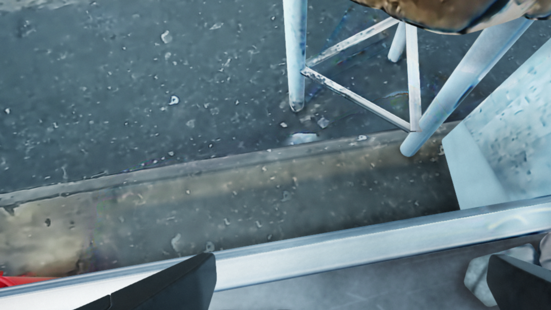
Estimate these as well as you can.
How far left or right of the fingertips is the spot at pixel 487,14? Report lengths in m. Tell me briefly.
Maybe 0.176 metres to the right.

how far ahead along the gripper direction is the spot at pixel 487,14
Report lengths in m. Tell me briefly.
0.307 metres or so.

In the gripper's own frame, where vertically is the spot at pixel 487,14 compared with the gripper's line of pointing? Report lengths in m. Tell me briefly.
Estimate: 0.140 metres up.

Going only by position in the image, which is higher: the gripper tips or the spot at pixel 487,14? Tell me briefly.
In the image, the spot at pixel 487,14 appears higher than the gripper tips.

